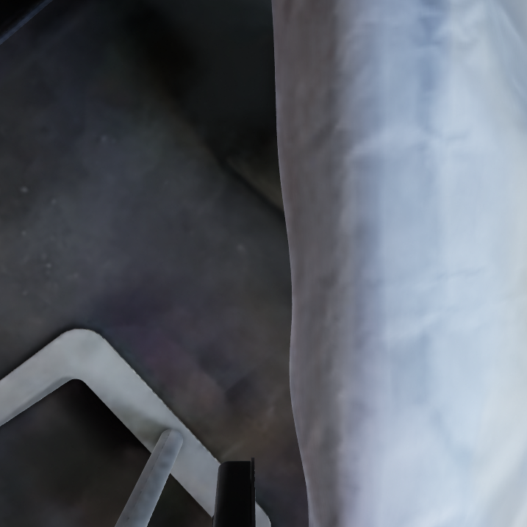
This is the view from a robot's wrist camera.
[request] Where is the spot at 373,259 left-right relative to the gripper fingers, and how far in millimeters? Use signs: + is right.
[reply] -5
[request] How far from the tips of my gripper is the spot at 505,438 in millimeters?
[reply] 51
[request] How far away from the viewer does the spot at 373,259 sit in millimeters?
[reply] 181
